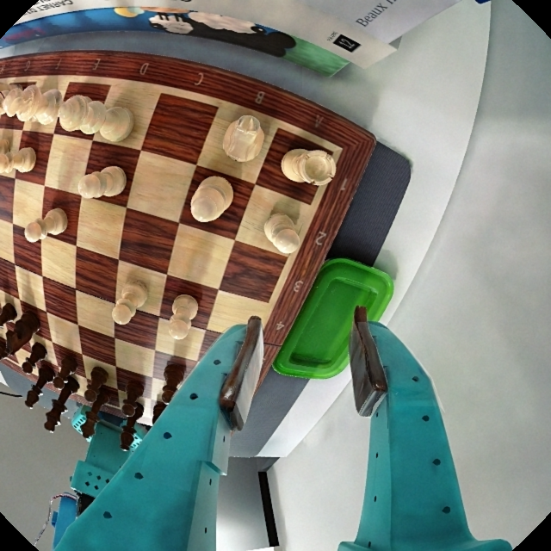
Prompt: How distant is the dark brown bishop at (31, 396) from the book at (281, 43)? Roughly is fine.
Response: 30 cm

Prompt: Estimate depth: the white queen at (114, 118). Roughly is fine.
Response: 8 cm

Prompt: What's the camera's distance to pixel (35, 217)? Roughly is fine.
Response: 10 cm

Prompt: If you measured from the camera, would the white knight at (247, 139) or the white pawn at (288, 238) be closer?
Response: The white knight

